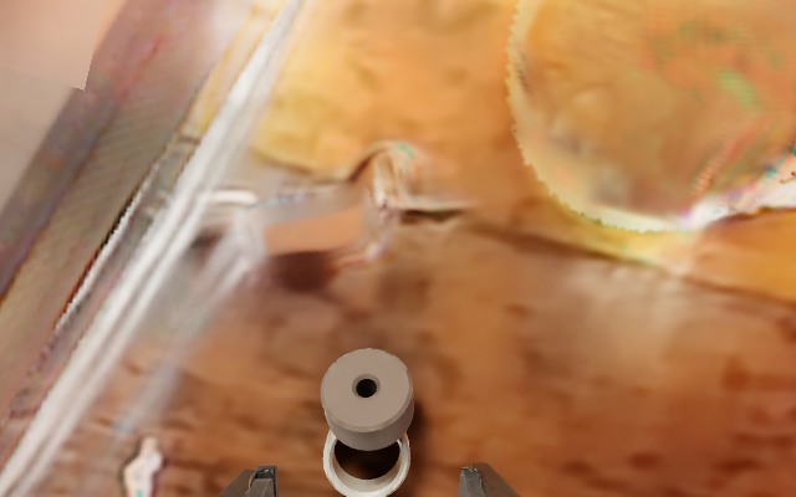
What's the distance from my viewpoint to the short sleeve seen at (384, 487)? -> 11.9 centimetres
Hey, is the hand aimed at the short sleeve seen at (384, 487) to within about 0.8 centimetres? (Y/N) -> N
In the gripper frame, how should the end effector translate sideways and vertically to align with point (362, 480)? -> 0.2 centimetres to the left, 2.1 centimetres down
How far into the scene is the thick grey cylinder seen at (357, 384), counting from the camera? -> 11.3 centimetres
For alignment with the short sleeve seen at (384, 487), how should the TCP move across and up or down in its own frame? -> 0.3 centimetres to the right, 1.8 centimetres down
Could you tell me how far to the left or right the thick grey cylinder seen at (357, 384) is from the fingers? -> 0.2 centimetres to the left
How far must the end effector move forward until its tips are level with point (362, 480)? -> 2.5 centimetres
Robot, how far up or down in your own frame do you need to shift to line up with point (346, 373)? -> 0.6 centimetres up
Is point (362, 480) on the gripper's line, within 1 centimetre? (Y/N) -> N
